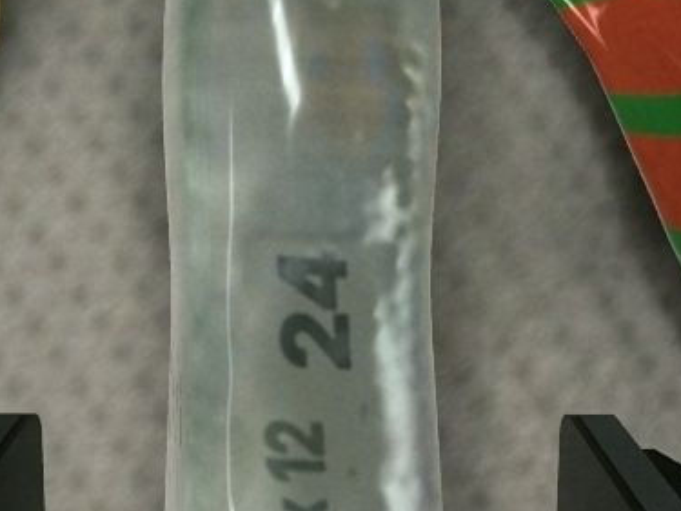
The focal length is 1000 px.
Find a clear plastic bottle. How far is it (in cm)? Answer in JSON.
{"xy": [266, 433], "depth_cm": 15.7}
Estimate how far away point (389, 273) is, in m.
0.167
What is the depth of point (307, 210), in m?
0.162
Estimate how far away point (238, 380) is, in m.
0.158
